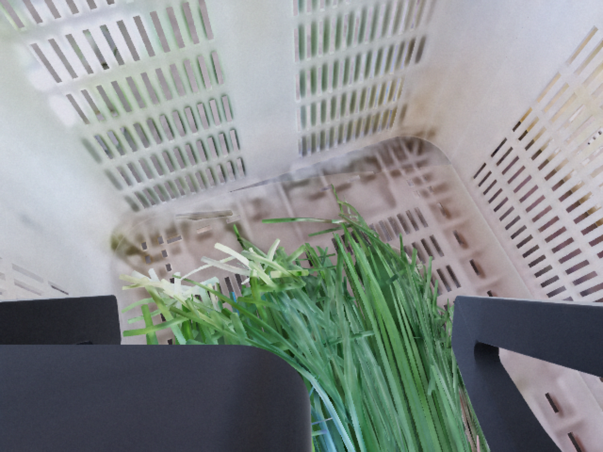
If you measured from the camera, would the spot at [30, 171] or the white plastic basket at [500, 59] be closer?
the spot at [30, 171]

How far away does the spot at [245, 6] sit from the point where this was shot in cm? Round it.
approximately 32cm

What's the camera depth reading for the spot at [41, 175] in cm? Round it.
approximately 36cm

distance from camera to the spot at [57, 417] in cm? Round it.
approximately 3cm

So how far away from us is the spot at [247, 188] in this picture in cm? Round it.
approximately 52cm

What's the distance between the spot at [57, 417] and the white plastic basket at [500, 59] in cm? Round it.
approximately 45cm

The spot at [279, 234] is how far from the camera in cm? Round it.
approximately 50cm

If I'm looking through this camera, how far away is the spot at [553, 304] in cm? Round it.
approximately 7cm

